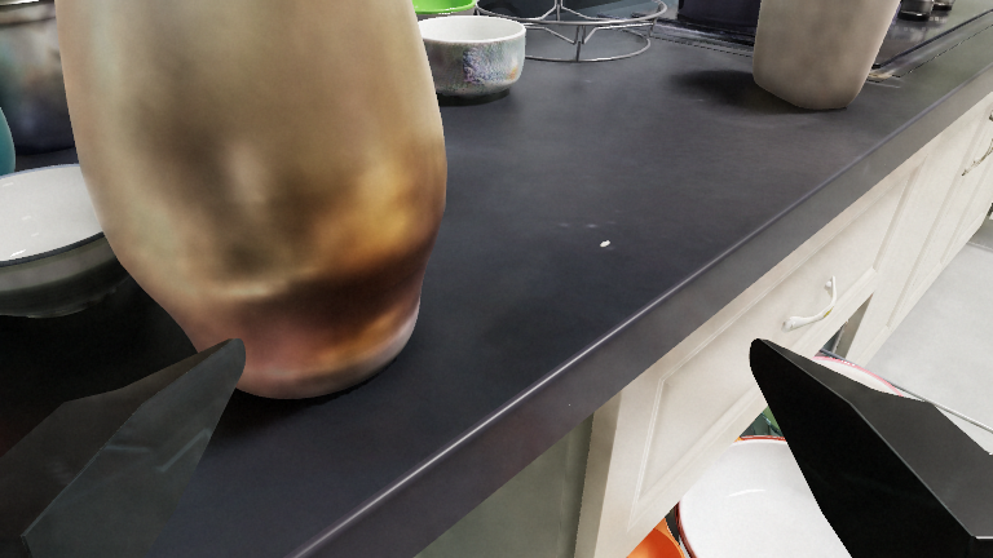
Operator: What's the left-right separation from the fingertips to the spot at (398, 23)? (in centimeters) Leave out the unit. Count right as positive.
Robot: -3.2
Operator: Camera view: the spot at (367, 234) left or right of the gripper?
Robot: left
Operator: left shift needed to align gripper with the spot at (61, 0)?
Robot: Yes
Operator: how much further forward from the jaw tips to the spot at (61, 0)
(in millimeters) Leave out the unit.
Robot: 69
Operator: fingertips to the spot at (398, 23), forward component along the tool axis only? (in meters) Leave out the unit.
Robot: 0.092
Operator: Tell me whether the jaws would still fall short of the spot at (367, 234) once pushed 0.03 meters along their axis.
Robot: Yes
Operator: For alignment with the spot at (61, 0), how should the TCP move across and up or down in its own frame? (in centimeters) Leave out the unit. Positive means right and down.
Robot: -12.4, -6.8
